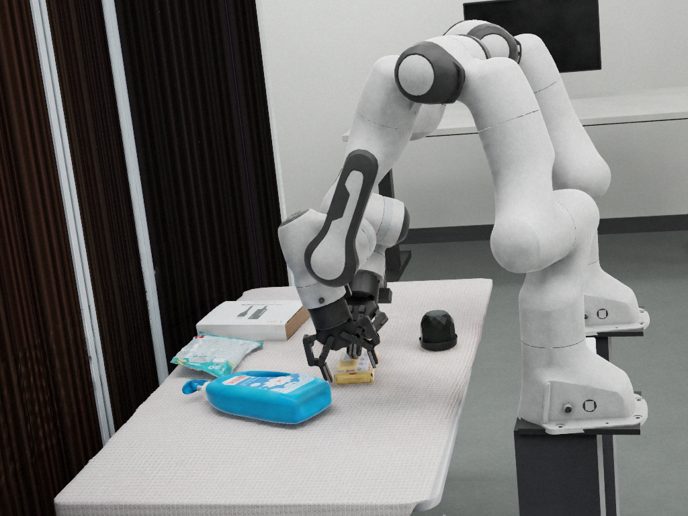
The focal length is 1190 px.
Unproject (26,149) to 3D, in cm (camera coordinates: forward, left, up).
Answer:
(234.4, 62.7, 21.4)

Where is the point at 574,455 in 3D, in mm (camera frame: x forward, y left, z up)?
(2031, -394, -337)

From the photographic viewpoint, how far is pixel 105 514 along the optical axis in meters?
1.933

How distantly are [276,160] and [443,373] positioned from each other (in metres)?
1.172

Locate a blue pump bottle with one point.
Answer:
(242, 389)

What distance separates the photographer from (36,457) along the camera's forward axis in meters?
2.355

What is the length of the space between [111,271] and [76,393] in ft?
1.163

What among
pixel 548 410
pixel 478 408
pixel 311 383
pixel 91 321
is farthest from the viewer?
pixel 478 408

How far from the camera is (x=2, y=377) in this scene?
7.381ft

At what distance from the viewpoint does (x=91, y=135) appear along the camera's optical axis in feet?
8.827

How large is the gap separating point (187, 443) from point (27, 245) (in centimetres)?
53.7

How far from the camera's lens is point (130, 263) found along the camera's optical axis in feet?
9.619

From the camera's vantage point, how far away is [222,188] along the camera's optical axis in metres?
3.208

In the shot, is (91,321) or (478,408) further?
(478,408)

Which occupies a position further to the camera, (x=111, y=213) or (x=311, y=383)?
(x=111, y=213)

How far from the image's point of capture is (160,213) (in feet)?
10.068

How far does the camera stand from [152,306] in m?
3.069

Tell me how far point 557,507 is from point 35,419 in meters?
1.030

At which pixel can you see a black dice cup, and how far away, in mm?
(439, 326), 2459 mm
